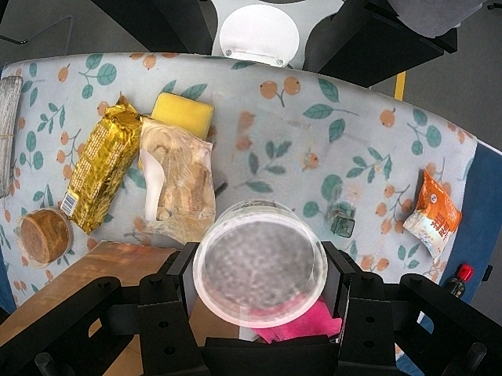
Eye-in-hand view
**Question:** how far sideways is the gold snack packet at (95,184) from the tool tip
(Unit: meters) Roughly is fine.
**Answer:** Approximately 0.19 metres to the left.

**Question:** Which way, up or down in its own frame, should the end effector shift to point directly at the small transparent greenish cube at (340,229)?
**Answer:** In the gripper's own frame, pointing straight at the small transparent greenish cube at (340,229) requires the gripper to move down.

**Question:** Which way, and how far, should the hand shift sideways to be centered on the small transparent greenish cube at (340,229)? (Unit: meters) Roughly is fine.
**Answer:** Looks like 0.11 metres to the right.

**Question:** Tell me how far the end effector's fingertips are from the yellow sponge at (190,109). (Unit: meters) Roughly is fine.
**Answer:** Something like 0.20 metres.

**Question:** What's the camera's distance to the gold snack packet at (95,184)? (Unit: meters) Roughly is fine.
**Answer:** I'd say 0.25 metres.

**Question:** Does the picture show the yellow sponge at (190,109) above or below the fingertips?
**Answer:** The yellow sponge at (190,109) appears above the fingertips in the picture.

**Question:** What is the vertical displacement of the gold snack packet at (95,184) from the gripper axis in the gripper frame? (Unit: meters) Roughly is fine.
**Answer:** About 0.02 metres up.

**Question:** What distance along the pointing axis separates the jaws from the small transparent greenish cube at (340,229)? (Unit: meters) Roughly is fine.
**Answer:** Roughly 0.17 metres ahead of the tips.

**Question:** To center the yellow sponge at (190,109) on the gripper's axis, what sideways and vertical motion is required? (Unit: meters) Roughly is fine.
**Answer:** The gripper should go 0.07 metres to the left and 0.10 metres up.

